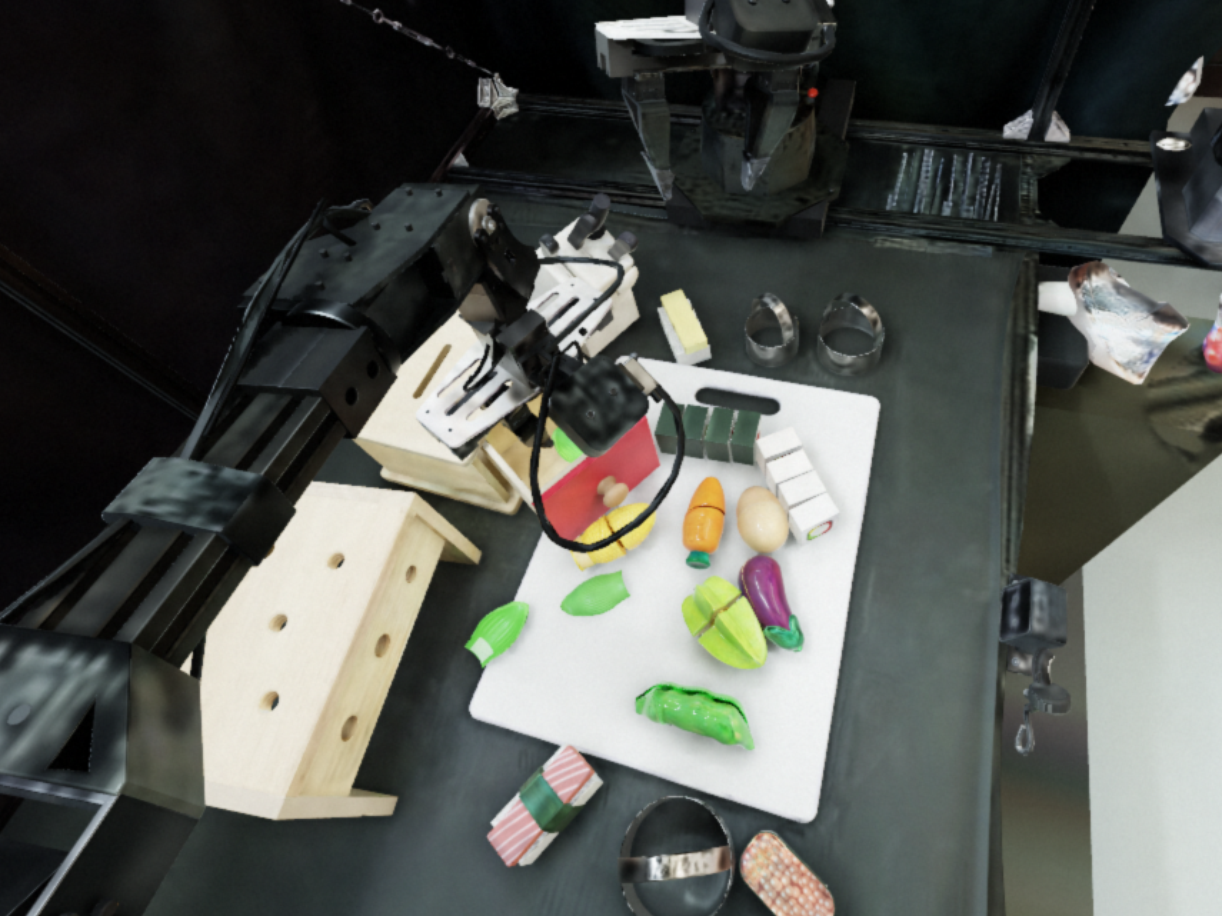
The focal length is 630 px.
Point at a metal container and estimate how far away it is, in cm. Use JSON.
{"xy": [648, 869], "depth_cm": 37.4}
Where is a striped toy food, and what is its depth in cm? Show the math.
Location: (545, 813)
Endpoints: (520, 787), (563, 828)
Apparent size = sqrt((563 - 520)^2 + (828 - 787)^2) = 59 px
Real size: about 4.2 cm
Distance = focal length * real size / apparent size = 630 * 4.2 / 59 = 44.8 cm
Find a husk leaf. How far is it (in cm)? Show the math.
Location: (496, 626)
Endpoints: (473, 651), (528, 607)
Apparent size = sqrt((528 - 473)^2 + (651 - 607)^2) = 70 px
Real size: about 5.5 cm
Distance = focal length * real size / apparent size = 630 * 5.5 / 70 = 49.5 cm
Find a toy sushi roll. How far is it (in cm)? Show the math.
Location: (809, 905)
Endpoints: (766, 906), (808, 867)
Apparent size = sqrt((808 - 766)^2 + (906 - 867)^2) = 57 px
Real size: about 3.4 cm
Distance = focal length * real size / apparent size = 630 * 3.4 / 57 = 37.6 cm
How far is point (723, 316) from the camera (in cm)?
69.9
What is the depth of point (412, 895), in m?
0.446
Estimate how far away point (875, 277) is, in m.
0.706
